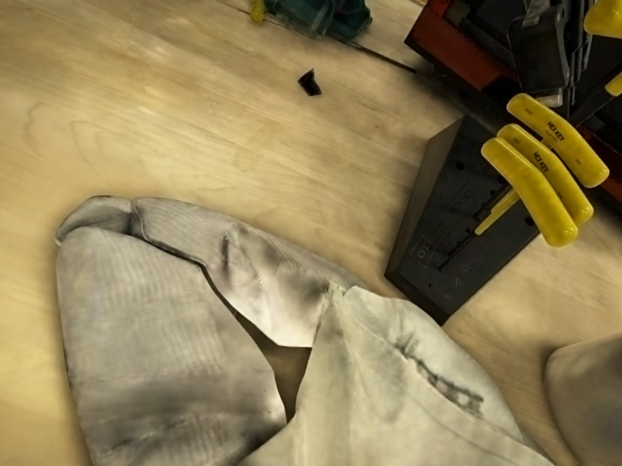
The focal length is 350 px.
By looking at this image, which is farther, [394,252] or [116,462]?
[394,252]

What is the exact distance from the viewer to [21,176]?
214 mm

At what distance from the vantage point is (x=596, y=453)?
22.6 centimetres

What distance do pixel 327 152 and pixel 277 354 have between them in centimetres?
18.7

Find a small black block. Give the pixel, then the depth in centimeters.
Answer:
(309, 77), 35.8 centimeters

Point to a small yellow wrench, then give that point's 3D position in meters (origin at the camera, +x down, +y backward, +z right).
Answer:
(538, 120), at (-0.073, -0.225, 0.147)

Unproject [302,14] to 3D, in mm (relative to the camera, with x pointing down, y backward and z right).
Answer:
(-250, -397, -9)

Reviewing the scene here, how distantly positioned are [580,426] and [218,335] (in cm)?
24.6

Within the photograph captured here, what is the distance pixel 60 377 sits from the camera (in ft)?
0.55

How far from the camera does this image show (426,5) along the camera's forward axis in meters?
0.39

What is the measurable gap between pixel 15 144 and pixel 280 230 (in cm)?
18.0

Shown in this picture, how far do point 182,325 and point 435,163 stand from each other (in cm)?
26.3

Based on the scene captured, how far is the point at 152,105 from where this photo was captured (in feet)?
0.92

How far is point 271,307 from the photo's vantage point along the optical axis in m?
0.19

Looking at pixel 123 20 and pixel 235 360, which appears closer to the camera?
pixel 235 360

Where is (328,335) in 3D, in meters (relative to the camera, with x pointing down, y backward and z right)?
(0.058, -0.199, 0.010)

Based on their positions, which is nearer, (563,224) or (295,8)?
(563,224)

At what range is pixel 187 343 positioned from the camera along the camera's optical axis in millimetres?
169

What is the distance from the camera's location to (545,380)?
263mm
